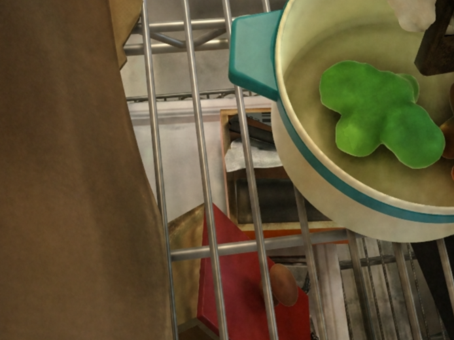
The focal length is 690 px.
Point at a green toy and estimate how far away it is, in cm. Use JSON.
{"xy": [344, 91], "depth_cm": 29.6}
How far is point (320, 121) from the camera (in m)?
0.32
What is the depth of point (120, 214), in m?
0.26
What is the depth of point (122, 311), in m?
0.24
